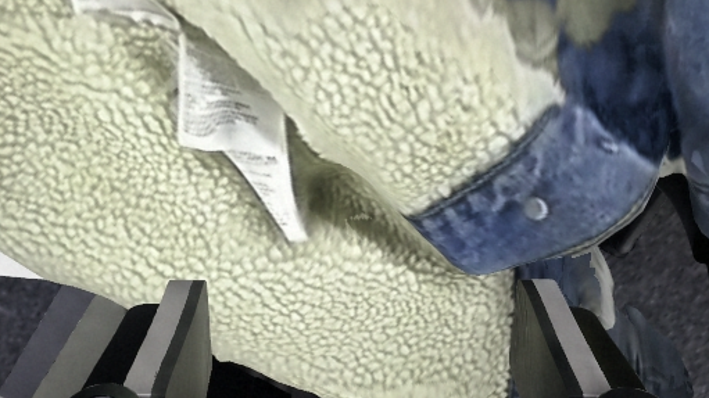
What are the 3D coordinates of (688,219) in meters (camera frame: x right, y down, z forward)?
(0.286, 0.018, 0.624)

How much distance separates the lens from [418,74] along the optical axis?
24.1 cm

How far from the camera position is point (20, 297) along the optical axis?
1.231 meters

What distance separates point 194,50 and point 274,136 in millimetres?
44

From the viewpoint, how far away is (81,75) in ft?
0.911

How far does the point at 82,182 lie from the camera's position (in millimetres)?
291

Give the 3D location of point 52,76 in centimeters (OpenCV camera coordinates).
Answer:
(-11.6, -4.7, 27.7)

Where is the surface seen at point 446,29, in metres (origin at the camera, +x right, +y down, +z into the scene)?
(0.031, -0.057, 0.245)

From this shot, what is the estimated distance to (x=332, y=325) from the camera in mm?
322

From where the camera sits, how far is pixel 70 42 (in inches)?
10.69

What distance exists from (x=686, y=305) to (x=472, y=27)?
4.004 ft

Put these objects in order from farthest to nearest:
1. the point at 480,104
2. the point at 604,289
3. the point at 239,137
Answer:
1. the point at 239,137
2. the point at 604,289
3. the point at 480,104

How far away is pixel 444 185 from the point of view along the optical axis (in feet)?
0.856

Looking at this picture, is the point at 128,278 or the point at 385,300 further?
the point at 385,300

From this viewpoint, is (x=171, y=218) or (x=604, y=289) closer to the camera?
(x=604, y=289)

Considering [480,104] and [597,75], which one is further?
[597,75]

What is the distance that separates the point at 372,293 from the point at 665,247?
3.530ft

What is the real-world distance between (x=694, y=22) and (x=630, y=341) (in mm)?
195

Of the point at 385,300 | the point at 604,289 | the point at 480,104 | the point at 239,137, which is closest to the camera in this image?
the point at 480,104

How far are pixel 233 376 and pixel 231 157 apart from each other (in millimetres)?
677

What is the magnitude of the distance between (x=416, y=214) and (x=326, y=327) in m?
0.076

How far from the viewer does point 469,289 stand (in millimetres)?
328

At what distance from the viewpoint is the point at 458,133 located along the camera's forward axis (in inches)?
9.63
